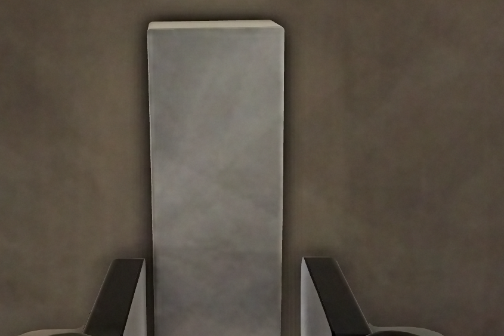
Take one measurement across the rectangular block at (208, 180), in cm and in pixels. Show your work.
Real size ≈ 2.6 cm
Edge pixels: (151, 180), (282, 180)
Size in the image = 282 − 151 = 131 px
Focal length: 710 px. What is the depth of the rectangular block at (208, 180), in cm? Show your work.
Distance = focal length × real size / size in the image = 710 × 2.6 / 131 = 14.1 cm
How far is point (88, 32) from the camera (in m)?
0.148
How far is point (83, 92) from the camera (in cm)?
15.1
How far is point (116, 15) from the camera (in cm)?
14.7
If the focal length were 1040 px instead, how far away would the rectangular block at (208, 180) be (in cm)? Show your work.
Distance = focal length × real size / size in the image = 1040 × 2.6 / 131 = 20.6 cm
